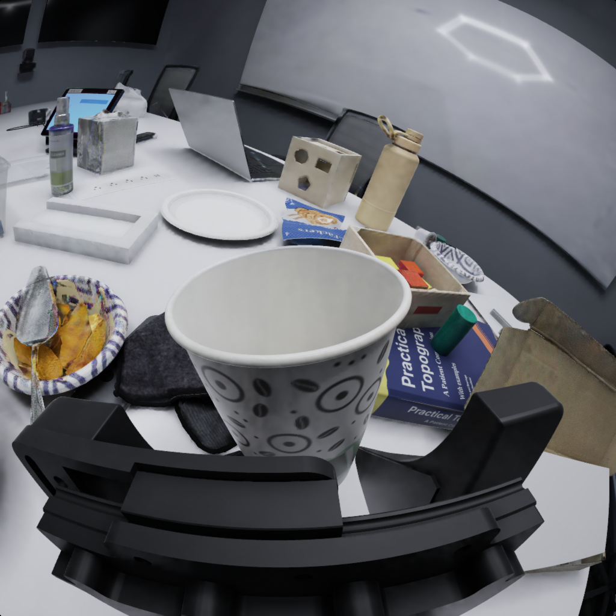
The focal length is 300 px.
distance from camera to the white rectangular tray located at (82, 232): 32.3cm.
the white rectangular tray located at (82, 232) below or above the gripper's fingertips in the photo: Above.
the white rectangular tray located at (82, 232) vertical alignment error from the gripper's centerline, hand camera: Up by 10.6cm.
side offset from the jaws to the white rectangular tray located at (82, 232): Left by 29.6cm.
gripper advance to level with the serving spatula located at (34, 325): 8.0cm.
